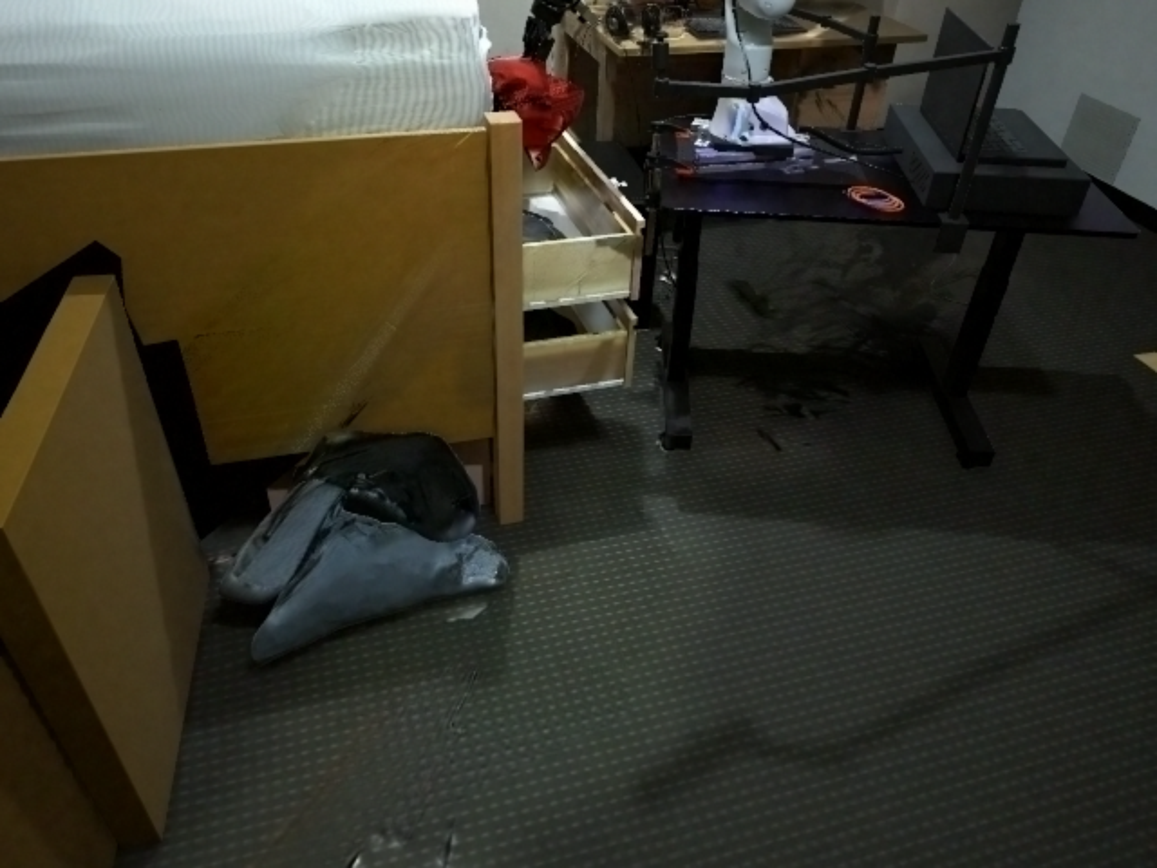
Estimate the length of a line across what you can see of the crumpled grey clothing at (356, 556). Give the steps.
Real span ≈ 30.6 cm
Edges: (332, 484), (377, 618)
Span in the image = √((377 − 332)² + (618 − 484)²) = 141 px
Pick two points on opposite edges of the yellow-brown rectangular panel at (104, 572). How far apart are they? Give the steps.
Real span ≈ 92.0 cm
Edges: (104, 275), (104, 819)
Span in the image = 819 − 275 = 544 px
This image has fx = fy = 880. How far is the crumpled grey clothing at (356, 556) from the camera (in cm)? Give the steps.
Distance from the camera = focal length × real span / span in the image = 880 × 30.6 / 141 = 191.0 cm
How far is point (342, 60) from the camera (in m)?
1.58
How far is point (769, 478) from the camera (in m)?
2.43
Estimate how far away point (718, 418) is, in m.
2.64
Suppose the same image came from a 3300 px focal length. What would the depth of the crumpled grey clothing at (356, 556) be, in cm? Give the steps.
Distance from the camera = focal length × real span / span in the image = 3300 × 30.6 / 141 = 716.2 cm
